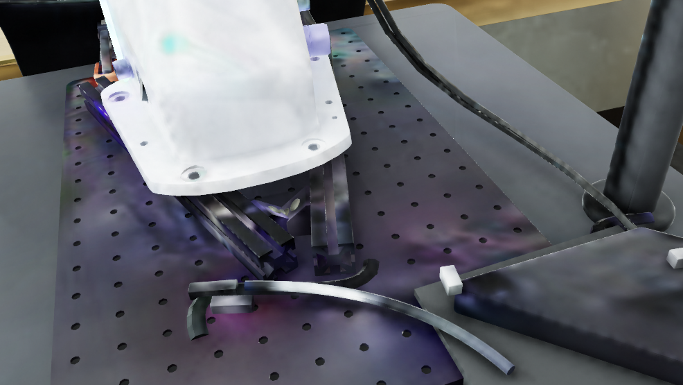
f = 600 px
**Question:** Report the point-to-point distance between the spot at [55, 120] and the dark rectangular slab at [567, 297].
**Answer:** about 47.5 centimeters

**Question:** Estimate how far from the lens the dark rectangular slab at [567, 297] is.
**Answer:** about 31.5 centimeters

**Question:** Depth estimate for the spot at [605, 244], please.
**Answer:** about 34.4 centimeters

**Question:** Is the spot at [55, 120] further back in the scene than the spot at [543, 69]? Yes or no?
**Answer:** no

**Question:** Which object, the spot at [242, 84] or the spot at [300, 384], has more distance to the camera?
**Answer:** the spot at [242, 84]

